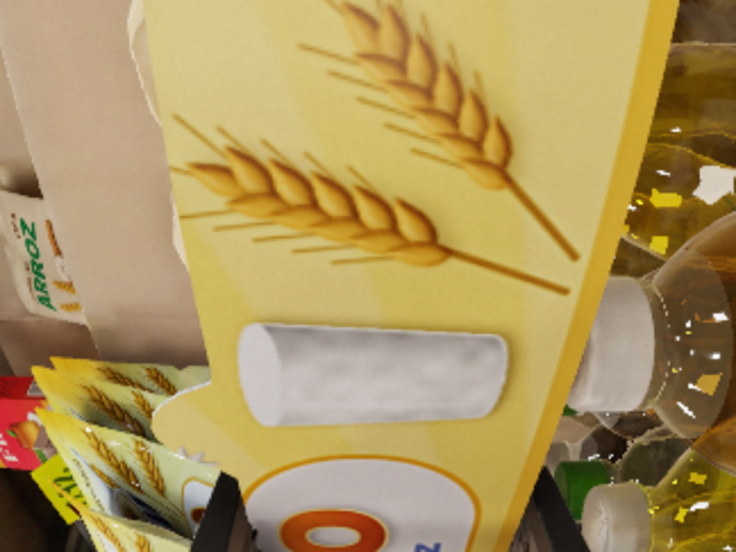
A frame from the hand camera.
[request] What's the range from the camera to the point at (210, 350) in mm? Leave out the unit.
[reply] 65
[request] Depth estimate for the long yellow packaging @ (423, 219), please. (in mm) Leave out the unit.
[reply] 55
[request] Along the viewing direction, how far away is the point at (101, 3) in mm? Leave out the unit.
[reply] 183
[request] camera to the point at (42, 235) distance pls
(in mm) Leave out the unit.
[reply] 383
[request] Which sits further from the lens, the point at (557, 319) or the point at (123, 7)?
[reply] point at (123, 7)
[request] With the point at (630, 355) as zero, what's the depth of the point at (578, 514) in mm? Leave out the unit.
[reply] 145
